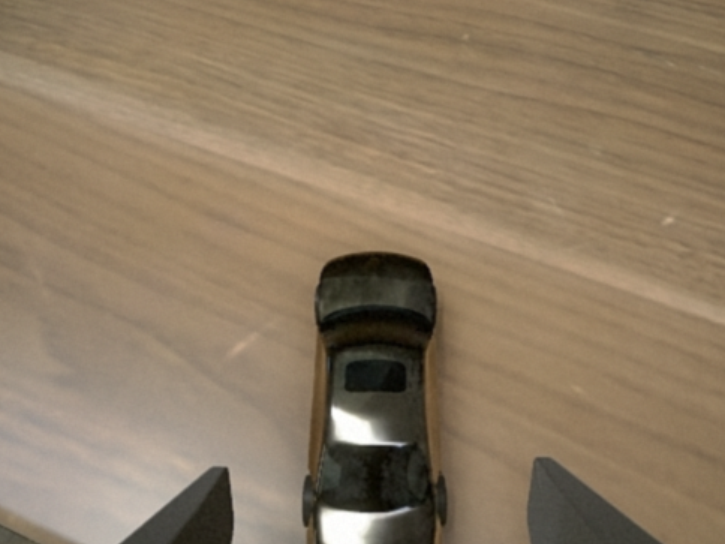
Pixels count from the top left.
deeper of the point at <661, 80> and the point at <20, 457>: The point at <661, 80>.
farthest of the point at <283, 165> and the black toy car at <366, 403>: The point at <283, 165>.
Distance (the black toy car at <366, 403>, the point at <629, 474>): 0.064 metres.
